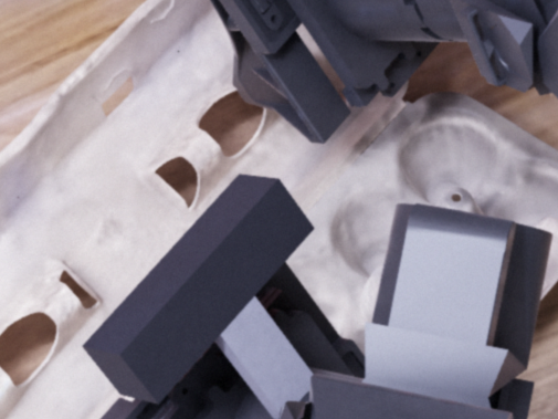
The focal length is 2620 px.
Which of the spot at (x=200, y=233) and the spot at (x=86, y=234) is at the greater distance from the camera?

The spot at (x=86, y=234)

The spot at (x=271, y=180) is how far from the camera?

94.9cm

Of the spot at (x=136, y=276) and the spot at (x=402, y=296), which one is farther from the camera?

The spot at (x=136, y=276)

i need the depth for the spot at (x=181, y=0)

119.2cm

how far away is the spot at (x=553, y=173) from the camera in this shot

117.6cm

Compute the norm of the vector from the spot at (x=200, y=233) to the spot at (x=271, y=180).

3.2cm

